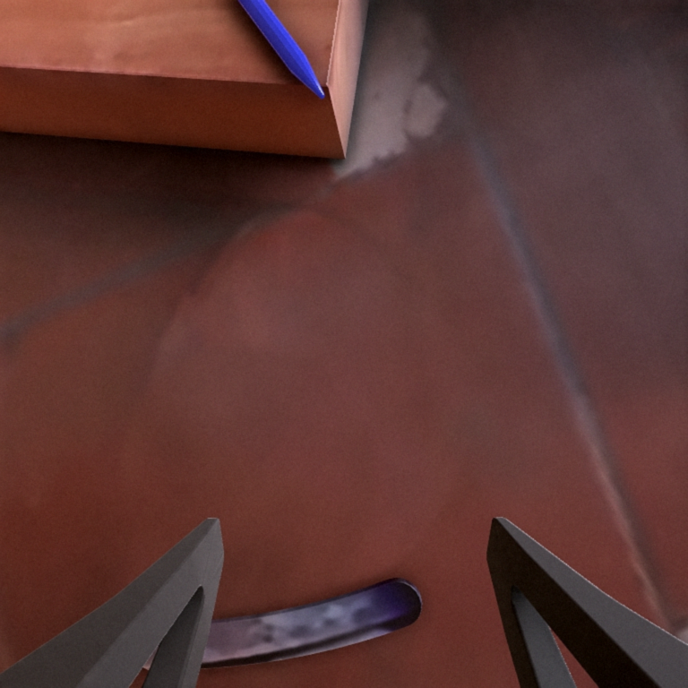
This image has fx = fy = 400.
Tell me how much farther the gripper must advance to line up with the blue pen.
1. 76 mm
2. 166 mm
1
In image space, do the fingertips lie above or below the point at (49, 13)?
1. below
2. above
1
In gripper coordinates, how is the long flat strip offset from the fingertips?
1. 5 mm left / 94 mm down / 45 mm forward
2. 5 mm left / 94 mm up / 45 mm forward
1
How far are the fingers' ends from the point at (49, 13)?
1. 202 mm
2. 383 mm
1
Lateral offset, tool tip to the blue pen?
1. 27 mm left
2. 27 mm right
1
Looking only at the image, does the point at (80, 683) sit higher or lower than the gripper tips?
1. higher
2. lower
2
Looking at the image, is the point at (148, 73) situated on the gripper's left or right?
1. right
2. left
2
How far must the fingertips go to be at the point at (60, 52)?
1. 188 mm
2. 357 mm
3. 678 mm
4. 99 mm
1
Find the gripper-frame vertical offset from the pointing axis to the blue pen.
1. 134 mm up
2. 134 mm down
1
